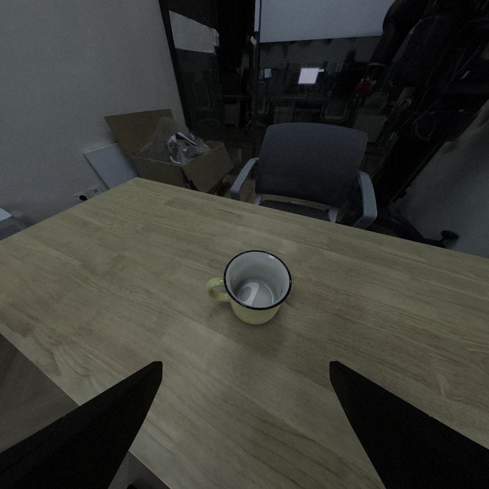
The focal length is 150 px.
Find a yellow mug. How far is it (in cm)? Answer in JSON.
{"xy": [246, 289], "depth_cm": 28.2}
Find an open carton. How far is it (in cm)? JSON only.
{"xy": [200, 166], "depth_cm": 137.7}
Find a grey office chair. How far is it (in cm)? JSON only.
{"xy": [282, 165], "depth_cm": 79.8}
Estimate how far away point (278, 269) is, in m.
0.24
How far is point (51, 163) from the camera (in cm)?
104.5
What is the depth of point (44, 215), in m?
1.08
